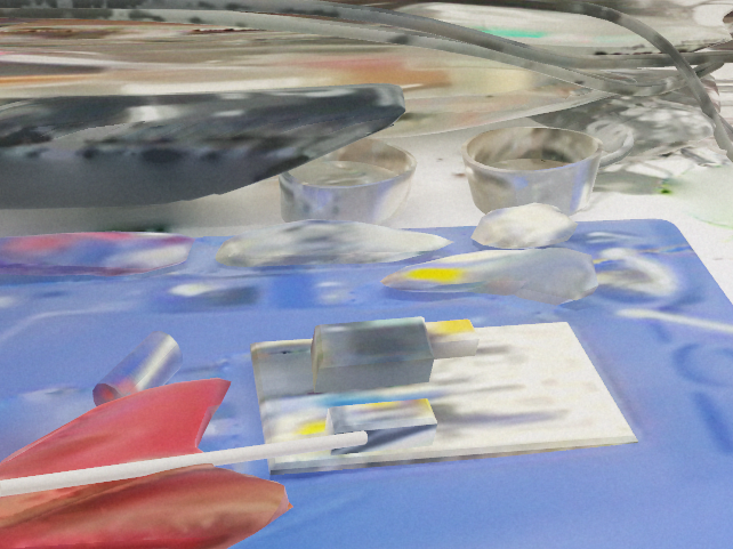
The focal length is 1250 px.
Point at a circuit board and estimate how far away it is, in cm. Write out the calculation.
Position in the image: (379, 376)
Edges: (258, 402), (599, 376)
Size in pixels = √((599 - 258)² + (402 - 376)²) = 342 px
Physical size ≈ 15.4 cm
Depth = focal length × physical size / size in pixels = 1250 × 15.4 / 342 = 56.3 cm
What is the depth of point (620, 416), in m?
0.536
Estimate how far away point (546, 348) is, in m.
0.585
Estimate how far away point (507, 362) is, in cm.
57.4
